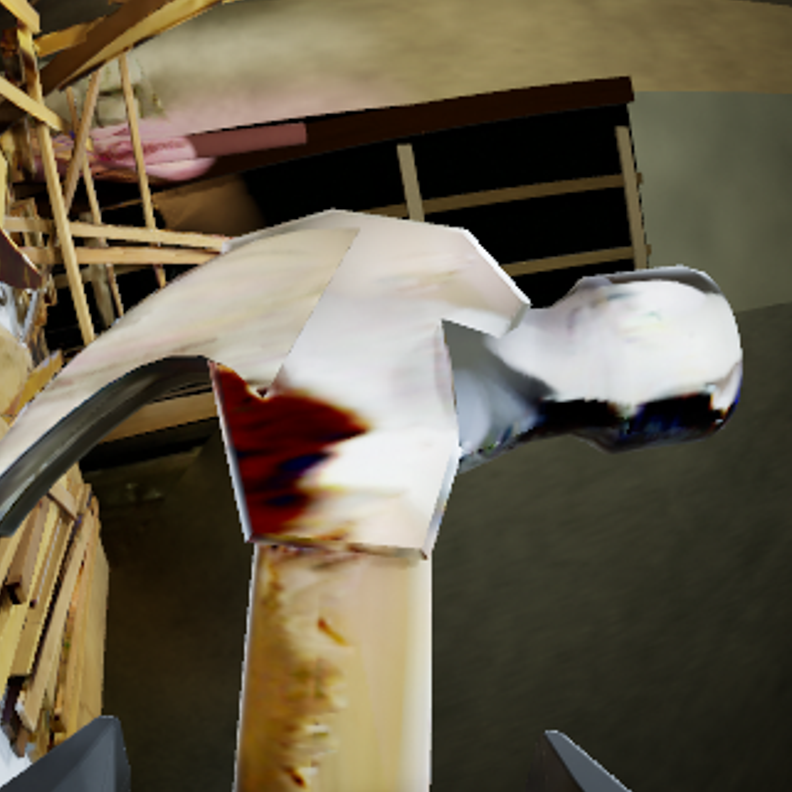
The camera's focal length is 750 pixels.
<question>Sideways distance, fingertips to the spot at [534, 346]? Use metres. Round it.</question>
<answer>right: 0.03 metres</answer>
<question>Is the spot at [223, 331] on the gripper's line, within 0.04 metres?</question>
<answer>no</answer>
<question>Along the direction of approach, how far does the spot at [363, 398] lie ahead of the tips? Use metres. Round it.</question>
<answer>~0.01 metres</answer>
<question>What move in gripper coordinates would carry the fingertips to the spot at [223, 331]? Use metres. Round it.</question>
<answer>left: 0.01 metres, up: 0.06 metres, forward: 0.01 metres</answer>
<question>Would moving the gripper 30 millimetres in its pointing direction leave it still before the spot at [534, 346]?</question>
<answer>no</answer>
